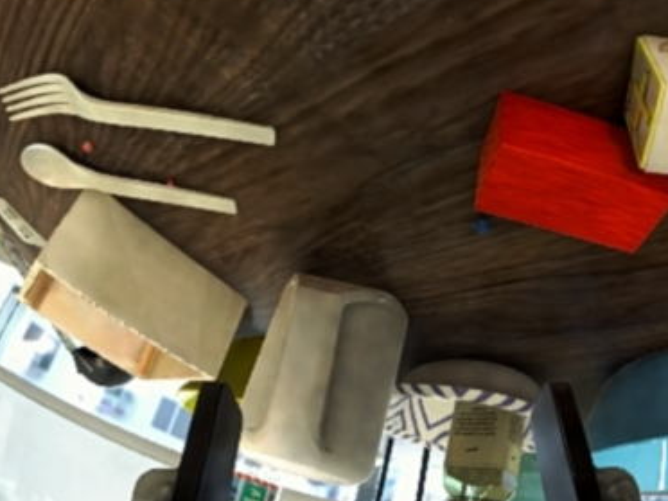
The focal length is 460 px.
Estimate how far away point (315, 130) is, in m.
0.17
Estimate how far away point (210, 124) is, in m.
0.17
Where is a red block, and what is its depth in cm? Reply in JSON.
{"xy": [607, 198], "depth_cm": 12.8}
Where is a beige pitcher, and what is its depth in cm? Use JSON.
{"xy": [302, 376], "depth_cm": 19.3}
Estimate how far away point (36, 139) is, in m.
0.21
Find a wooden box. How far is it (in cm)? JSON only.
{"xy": [79, 273], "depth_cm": 21.5}
